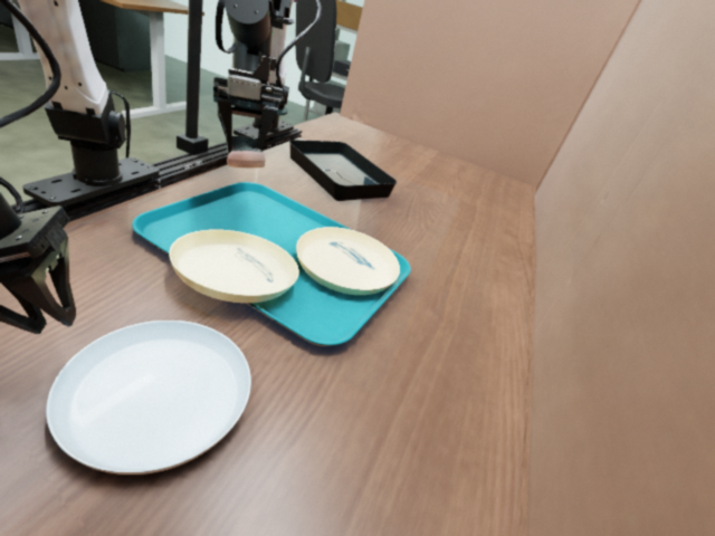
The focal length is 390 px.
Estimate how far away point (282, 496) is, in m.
0.368
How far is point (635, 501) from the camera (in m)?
0.272
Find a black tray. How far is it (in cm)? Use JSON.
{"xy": [327, 163], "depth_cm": 105.2}
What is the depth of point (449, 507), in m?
0.398
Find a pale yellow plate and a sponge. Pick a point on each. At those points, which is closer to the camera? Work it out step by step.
Pale yellow plate: pixel (344, 271), depth ≈ 66.9 cm
Sponge: pixel (241, 156), depth ≈ 56.4 cm
Comparison: 56.4 < 66.9
Closer to the camera: sponge
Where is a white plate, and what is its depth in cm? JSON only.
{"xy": [171, 366], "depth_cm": 44.4}
